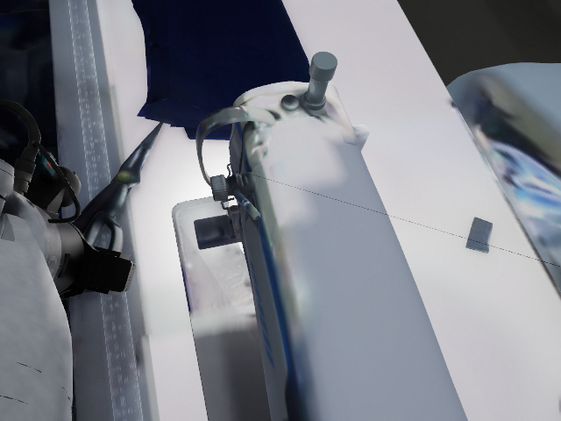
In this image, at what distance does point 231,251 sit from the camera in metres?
0.49

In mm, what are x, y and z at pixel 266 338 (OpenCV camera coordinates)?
(-9, 83, 286)

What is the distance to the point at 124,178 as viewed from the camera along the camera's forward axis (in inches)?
19.69

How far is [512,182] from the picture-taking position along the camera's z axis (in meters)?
0.68

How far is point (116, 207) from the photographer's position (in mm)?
482

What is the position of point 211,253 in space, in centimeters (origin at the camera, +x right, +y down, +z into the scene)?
(-7.7, 4.8, 49.1)

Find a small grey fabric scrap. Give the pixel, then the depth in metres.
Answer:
[480,232], 0.544 metres

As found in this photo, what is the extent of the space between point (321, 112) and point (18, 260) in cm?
21.4

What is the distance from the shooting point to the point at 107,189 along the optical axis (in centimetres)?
49.1

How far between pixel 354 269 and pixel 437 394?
78 mm

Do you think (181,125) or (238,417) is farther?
(181,125)

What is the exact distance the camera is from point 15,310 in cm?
12.9

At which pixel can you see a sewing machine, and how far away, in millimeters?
(290, 340), 249 millimeters

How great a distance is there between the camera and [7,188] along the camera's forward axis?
0.727 feet

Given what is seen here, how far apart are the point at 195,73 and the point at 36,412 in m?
0.53

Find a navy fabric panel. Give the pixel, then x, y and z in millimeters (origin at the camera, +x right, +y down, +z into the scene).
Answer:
(189, 123), at (-113, -109, 548)

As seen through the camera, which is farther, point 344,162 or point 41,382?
point 344,162

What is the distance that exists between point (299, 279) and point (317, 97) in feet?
0.42

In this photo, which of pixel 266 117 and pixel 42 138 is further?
pixel 42 138

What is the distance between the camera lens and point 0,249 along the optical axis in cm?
15.7
